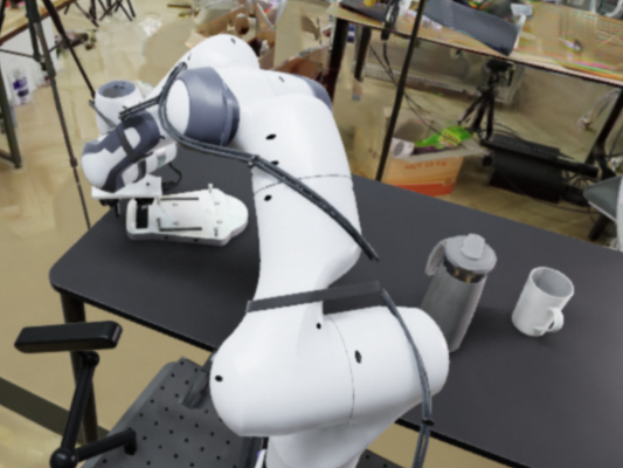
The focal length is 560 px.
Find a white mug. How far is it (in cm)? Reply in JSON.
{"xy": [555, 294], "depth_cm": 115.4}
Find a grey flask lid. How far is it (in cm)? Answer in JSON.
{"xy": [478, 259], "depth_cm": 97.3}
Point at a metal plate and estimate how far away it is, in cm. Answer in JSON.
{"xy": [217, 227], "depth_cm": 126.2}
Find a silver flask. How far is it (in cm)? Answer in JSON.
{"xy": [451, 312], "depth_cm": 102.7}
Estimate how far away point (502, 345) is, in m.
1.134
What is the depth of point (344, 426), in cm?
61.3
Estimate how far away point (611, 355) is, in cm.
114.4
